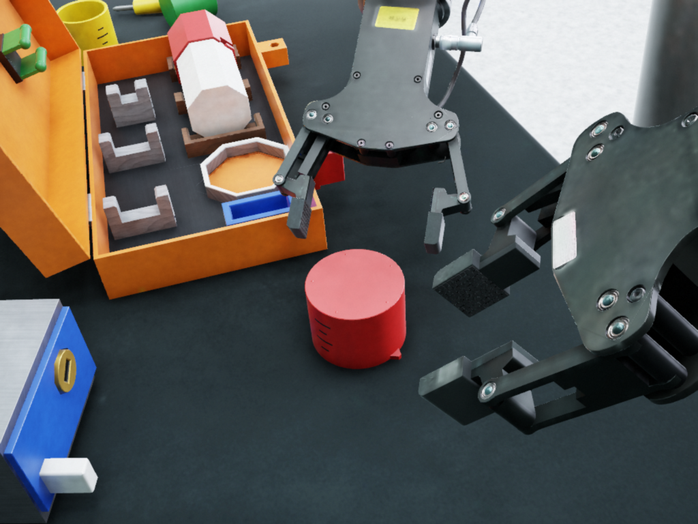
Estimate how far from the lens the canister at x=219, y=106 is.
Around 594 millimeters.
distance from the canister at x=219, y=106 to the red beaker at x=351, y=282?
Around 220 millimeters.
What distance is point x=386, y=495 from the camera at?
Around 394 millimeters.
